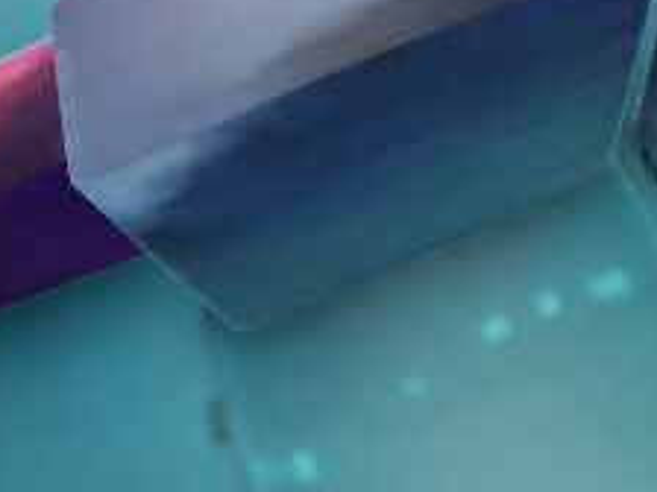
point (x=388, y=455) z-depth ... 11.5 centimetres.
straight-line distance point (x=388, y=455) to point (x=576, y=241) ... 5.1 centimetres.
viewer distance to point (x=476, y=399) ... 11.5 centimetres.
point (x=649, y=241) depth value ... 11.9 centimetres.
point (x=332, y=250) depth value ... 11.3 centimetres.
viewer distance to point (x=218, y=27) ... 8.3 centimetres.
